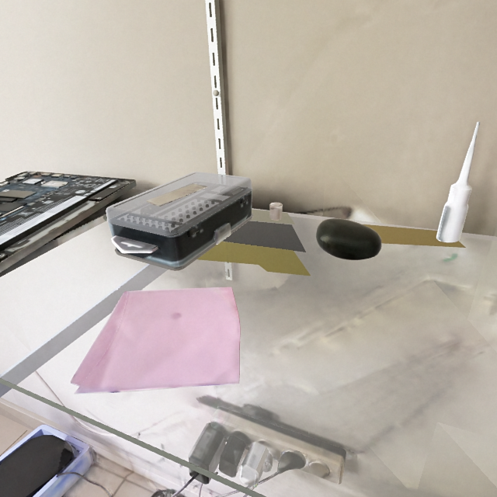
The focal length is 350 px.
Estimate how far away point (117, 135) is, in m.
0.557
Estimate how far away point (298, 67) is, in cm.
41.2
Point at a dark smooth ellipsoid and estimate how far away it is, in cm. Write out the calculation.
Position in the image: (355, 247)
Opposite edges: (316, 232), (381, 248)
Span in pixels = √((381 - 316)² + (248 - 232)²) = 67 px
Real span ≈ 6.7 cm
Depth = focal length · real span / span in pixels = 350 · 6.7 / 67 = 35.0 cm
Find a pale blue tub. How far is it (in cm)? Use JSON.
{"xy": [79, 452], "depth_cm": 105.9}
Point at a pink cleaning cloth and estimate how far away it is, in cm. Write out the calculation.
Position in the image: (130, 349)
Opposite edges: (93, 343), (239, 335)
Span in pixels = √((239 - 93)² + (343 - 335)²) = 146 px
Real span ≈ 10.8 cm
Depth = focal length · real span / span in pixels = 350 · 10.8 / 146 = 25.9 cm
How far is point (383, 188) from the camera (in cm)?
43.1
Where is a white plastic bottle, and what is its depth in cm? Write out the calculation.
Position in the image: (460, 194)
Opposite edges: (447, 242), (477, 122)
Span in pixels = √((477 - 447)² + (242 - 122)²) = 124 px
Real span ≈ 12.1 cm
Depth = focal length · real span / span in pixels = 350 · 12.1 / 124 = 34.2 cm
